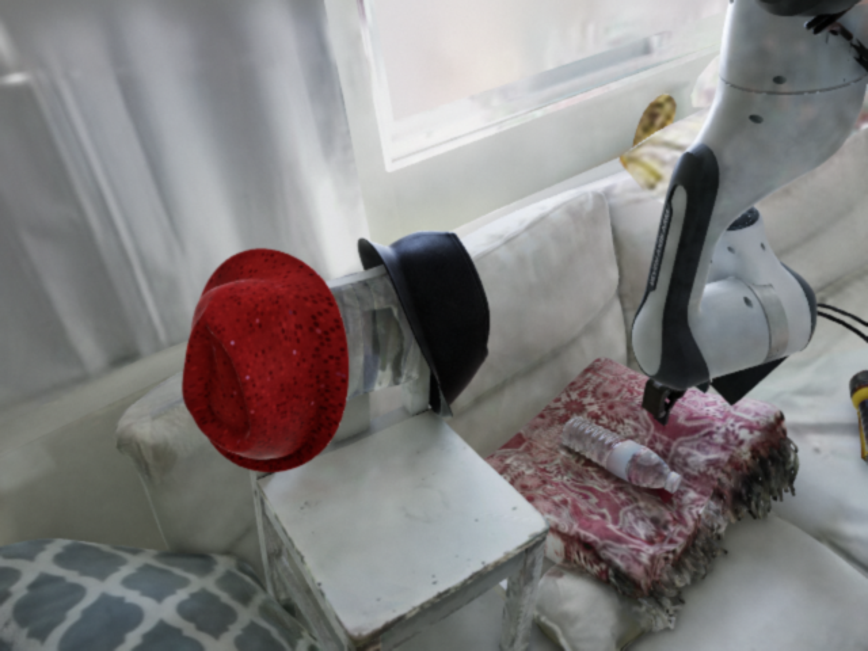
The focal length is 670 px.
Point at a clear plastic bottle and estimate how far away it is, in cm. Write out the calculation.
Pixel: (643, 467)
Edges: (564, 427), (665, 478)
Span in the image = √((665 − 564)² + (478 − 427)²) = 113 px
Actual span ≈ 17.4 cm
Distance from the camera = focal length × actual span / span in the image = 670 × 17.4 / 113 = 103.2 cm
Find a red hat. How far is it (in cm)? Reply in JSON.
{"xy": [266, 300], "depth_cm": 70.1}
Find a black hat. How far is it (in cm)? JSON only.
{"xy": [446, 332], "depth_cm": 82.1}
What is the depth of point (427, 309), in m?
0.803
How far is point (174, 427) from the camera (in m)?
0.882
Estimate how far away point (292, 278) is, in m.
0.725
